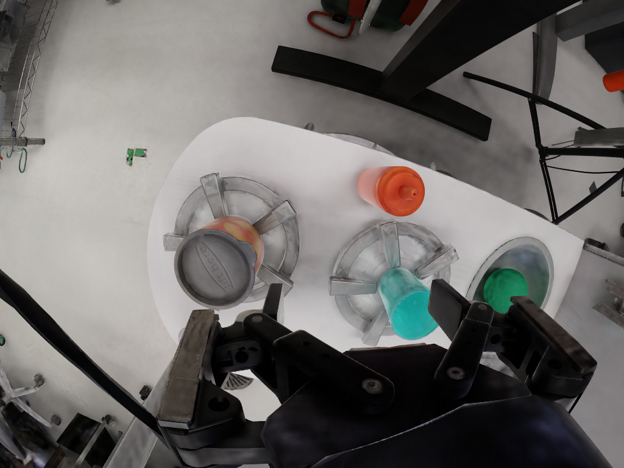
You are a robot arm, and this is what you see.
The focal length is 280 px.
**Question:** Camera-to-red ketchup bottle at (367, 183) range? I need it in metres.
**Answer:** about 0.220 metres

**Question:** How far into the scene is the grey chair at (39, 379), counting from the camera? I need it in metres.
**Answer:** about 0.873 metres

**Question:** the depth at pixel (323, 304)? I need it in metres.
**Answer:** about 0.301 metres

